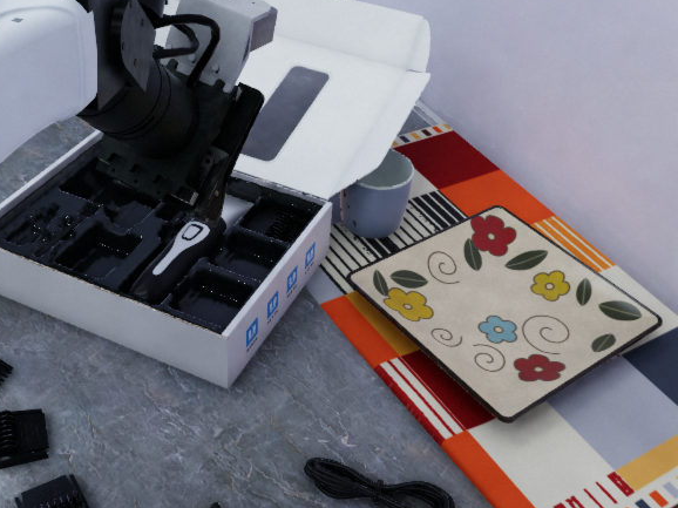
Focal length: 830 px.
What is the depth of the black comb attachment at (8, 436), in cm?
65.5
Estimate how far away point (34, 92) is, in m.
0.350
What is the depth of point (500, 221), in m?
0.854
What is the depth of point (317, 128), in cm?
85.2
